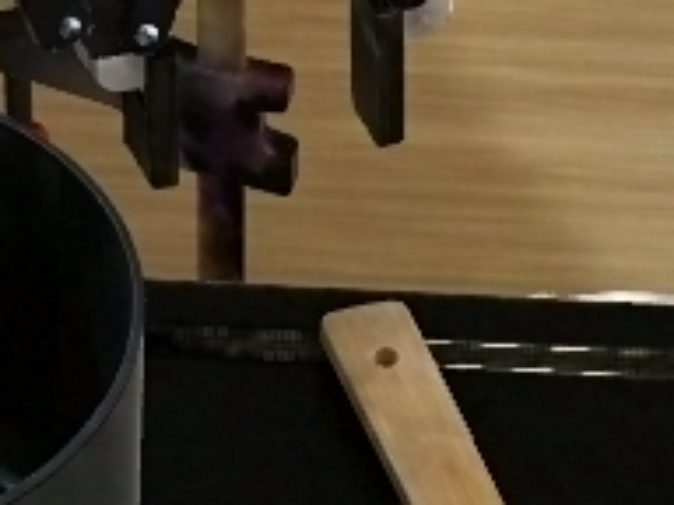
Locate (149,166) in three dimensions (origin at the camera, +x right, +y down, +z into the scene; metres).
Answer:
(-0.043, -0.020, 1.137)

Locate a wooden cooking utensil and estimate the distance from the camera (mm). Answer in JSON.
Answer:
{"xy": [444, 496], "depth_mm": 1292}

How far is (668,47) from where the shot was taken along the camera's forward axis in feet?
9.519

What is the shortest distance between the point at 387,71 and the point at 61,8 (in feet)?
0.276

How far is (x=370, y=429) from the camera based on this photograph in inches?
51.76

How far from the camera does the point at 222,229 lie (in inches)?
68.85

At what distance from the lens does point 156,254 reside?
9.016 ft

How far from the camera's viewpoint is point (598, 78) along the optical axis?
9.440 feet

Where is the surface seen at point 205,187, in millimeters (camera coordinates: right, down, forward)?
(-46, -23, 1740)

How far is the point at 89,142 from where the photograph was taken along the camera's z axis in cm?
281.8

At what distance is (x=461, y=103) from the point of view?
285.6cm

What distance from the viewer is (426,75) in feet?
9.429
